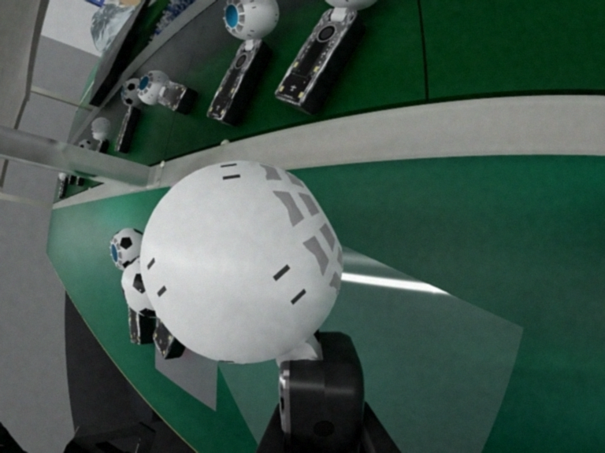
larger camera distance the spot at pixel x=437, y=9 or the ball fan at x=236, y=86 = ball fan at x=236, y=86
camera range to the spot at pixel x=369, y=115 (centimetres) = 22.8
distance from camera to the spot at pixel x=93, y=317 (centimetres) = 63.1
